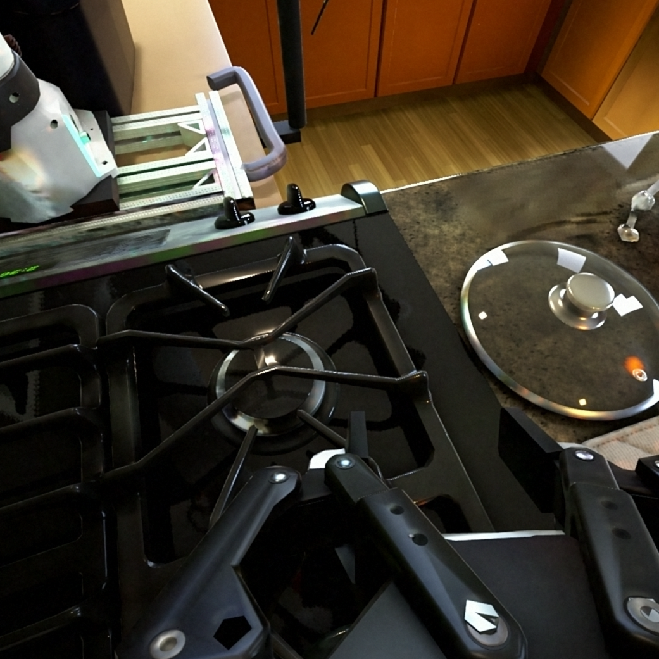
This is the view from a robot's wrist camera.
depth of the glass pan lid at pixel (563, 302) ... 33.0 centimeters
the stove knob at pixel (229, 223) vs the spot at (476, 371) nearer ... the spot at (476, 371)
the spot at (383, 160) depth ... 193.3 centimeters
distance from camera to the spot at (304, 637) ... 24.0 centimeters
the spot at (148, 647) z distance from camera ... 6.2 centimeters
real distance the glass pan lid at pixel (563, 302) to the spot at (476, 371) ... 9.6 centimeters
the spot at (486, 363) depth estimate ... 32.7 centimeters
